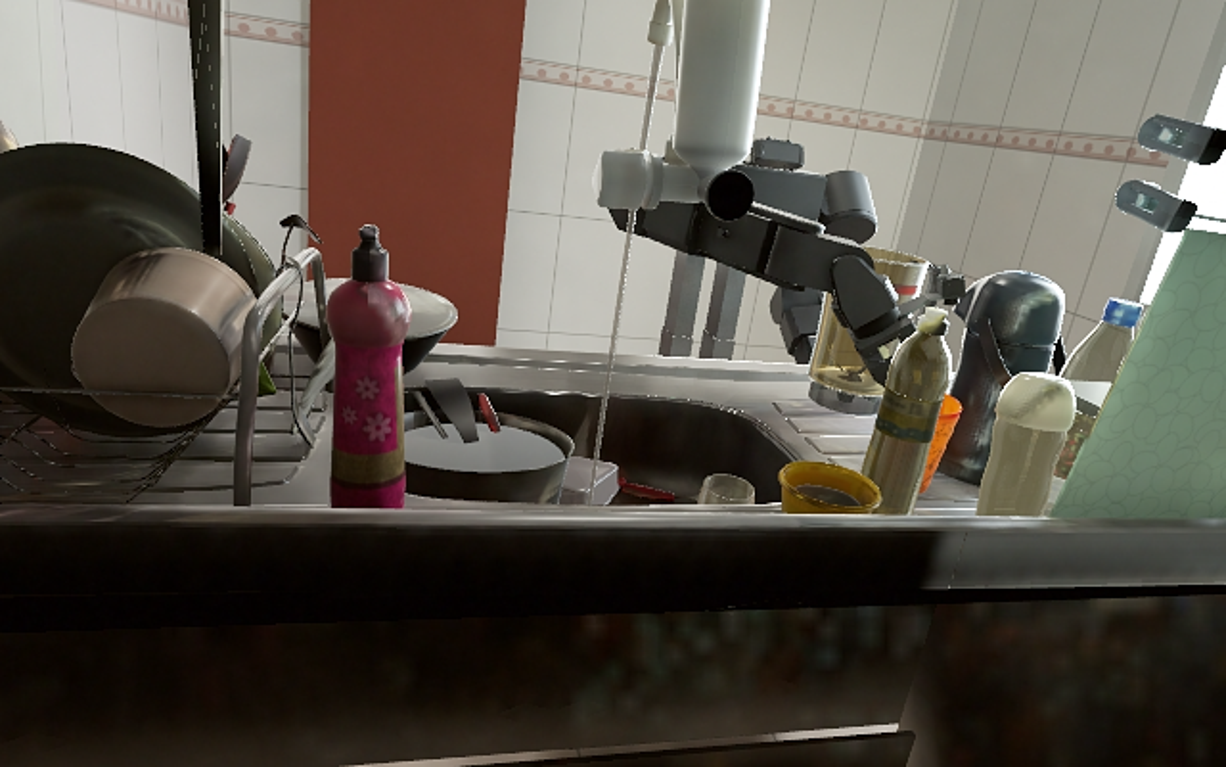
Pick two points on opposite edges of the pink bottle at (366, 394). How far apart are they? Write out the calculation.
Physical size: about 5.5 cm
Edges: (333, 394), (401, 394)
Size in the image = 401 - 333 = 68 px
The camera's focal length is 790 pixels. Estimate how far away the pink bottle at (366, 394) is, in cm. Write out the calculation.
Distance = focal length * physical size / size in the image = 790 * 5.5 / 68 = 63.9 cm
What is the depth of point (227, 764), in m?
1.365
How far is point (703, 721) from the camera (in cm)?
159.0
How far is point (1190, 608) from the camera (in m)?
1.113
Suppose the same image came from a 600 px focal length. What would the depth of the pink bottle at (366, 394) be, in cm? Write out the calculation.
Distance = focal length * physical size / size in the image = 600 * 5.5 / 68 = 48.5 cm
